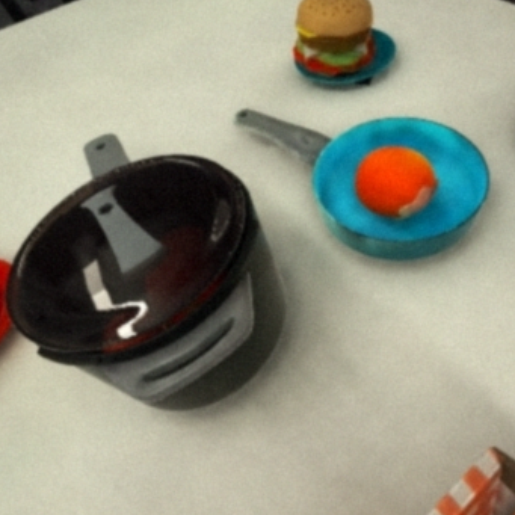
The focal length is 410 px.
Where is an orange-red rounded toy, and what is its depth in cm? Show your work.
Position in the image: (390, 188)
Endpoints: (358, 169), (433, 195)
Apparent size = √((433 − 358)² + (195 − 169)²) = 79 px
Real size ≈ 5.0 cm
Depth = focal length × real size ÷ apparent size = 410 × 5.0 ÷ 79 = 25.9 cm
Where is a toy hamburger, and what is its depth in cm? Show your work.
Position in the image: (320, 49)
Endpoints: (297, 30), (371, 30)
Apparent size = 371 − 297 = 74 px
Real size ≈ 6.6 cm
Depth = focal length × real size ÷ apparent size = 410 × 6.6 ÷ 74 = 36.6 cm
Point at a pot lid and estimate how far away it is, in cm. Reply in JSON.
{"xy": [77, 284], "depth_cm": 16.1}
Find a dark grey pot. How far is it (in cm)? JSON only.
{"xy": [240, 314], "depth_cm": 15.7}
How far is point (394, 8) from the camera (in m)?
0.458
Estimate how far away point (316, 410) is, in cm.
21.5
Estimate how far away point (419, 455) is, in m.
0.196
